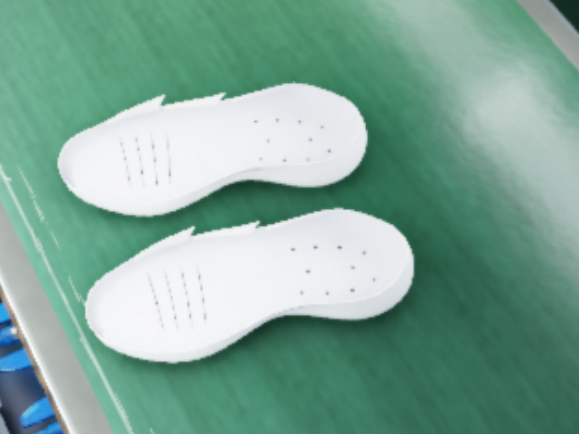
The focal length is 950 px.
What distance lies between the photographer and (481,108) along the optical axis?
2.812 feet

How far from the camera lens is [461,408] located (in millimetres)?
702

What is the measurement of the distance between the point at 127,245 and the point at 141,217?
2.8 centimetres

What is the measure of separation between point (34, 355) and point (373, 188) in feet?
1.008

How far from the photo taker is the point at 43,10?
0.872 meters

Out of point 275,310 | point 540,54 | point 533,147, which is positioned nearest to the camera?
point 275,310

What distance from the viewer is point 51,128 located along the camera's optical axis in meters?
0.802

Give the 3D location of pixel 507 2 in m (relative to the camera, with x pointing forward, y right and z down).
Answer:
(0.928, 0.197, -0.194)

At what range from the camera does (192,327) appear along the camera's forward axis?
0.706m

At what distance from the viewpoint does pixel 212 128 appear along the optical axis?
803mm

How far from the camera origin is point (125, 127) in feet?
2.613

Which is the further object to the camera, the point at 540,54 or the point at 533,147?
the point at 540,54

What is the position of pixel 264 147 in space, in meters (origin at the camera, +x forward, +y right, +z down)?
(0.793, -0.022, -0.056)

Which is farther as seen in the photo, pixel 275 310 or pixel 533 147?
pixel 533 147

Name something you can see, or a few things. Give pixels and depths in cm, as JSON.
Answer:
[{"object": "white sole", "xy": [186, 308], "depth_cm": 71.2}]

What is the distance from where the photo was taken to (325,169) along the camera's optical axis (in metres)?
0.774

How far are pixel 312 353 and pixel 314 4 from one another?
352 mm

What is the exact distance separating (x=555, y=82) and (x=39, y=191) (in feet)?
1.501
